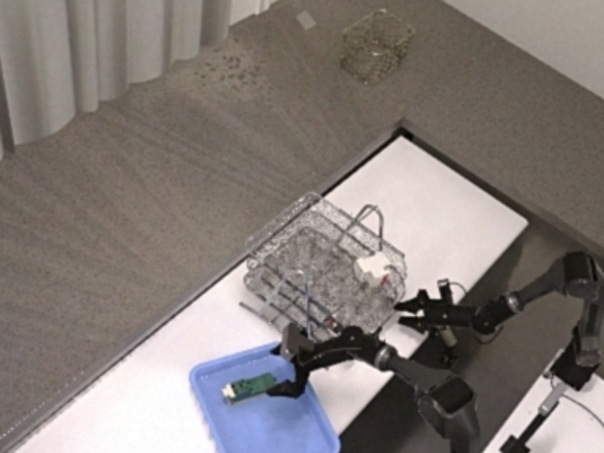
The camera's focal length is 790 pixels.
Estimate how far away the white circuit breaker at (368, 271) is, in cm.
190.5
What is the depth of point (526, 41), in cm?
276.8
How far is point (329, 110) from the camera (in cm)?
232.7
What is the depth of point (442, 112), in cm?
244.5
